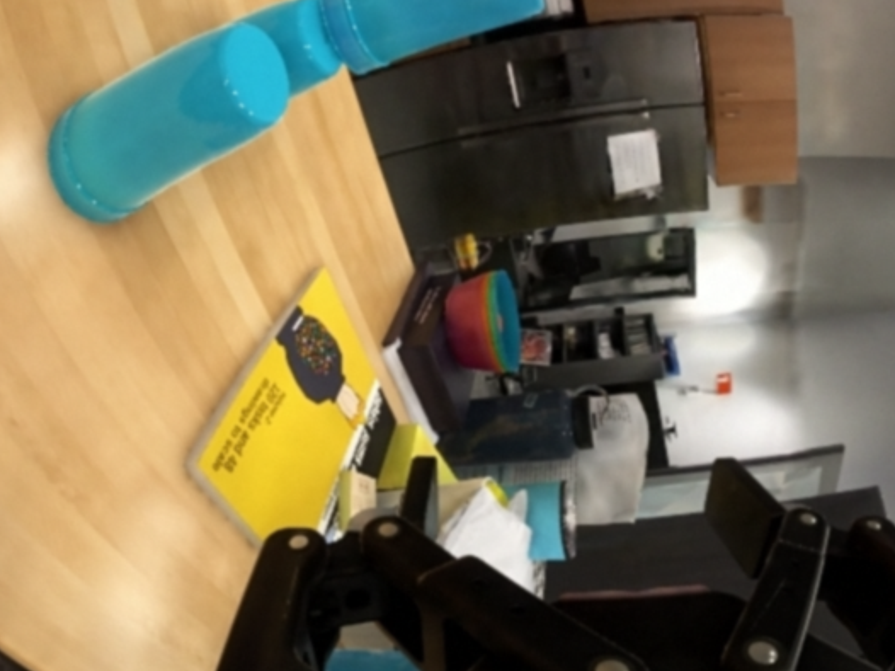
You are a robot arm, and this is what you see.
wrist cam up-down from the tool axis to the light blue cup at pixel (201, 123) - Up 13cm
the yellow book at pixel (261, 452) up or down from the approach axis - Down
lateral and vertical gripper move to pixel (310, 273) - Left 18cm, up 4cm
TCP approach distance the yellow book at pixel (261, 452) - 15cm
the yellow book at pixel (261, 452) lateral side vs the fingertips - Left
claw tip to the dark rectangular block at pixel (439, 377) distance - 42cm
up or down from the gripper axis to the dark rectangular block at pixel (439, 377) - Down
